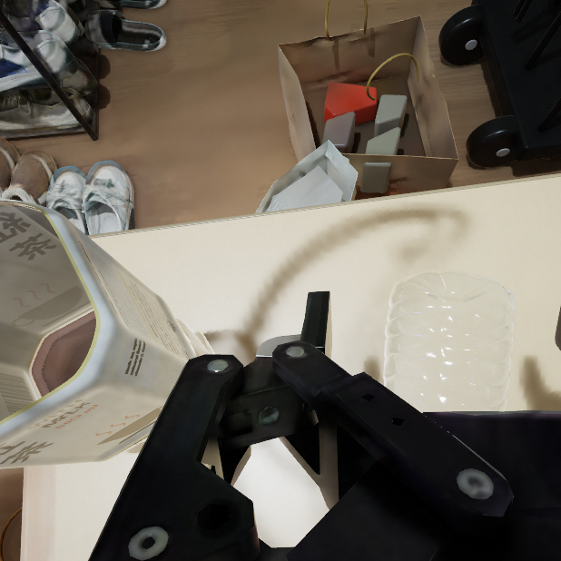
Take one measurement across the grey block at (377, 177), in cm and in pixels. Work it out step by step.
Actual size ≈ 5.0 cm
Edges: (362, 177), (389, 177)
Apparent size = 389 − 362 = 27 px
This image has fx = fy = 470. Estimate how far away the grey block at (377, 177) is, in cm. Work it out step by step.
Depth = focal length × actual size ÷ apparent size = 470 × 5.0 ÷ 27 = 87.0 cm
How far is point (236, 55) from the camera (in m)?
1.29
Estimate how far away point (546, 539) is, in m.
0.07
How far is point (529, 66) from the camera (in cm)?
108.9
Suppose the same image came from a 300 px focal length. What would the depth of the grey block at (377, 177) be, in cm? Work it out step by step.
Depth = focal length × actual size ÷ apparent size = 300 × 5.0 ÷ 27 = 55.6 cm
